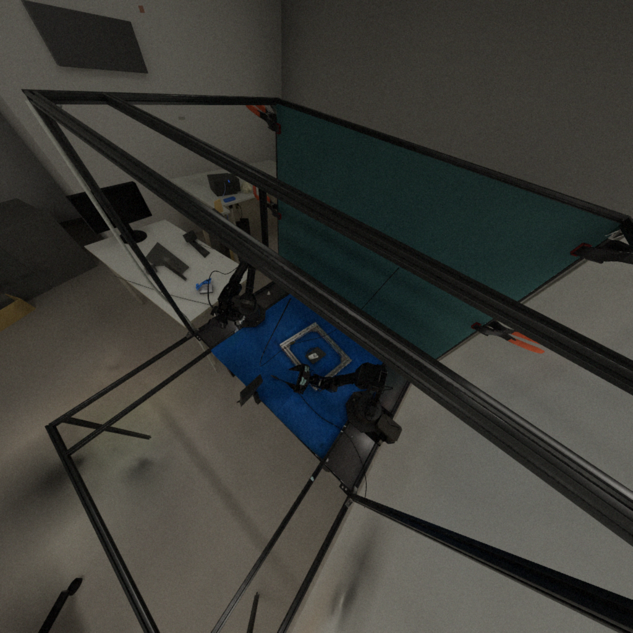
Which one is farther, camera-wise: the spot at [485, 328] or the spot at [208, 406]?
spot at [208, 406]
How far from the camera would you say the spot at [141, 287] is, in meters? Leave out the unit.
1.42
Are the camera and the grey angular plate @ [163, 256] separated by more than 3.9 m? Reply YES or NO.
NO
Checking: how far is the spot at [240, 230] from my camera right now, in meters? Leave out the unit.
0.23
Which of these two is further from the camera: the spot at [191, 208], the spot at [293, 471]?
spot at [293, 471]
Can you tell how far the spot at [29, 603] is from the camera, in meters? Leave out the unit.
1.02
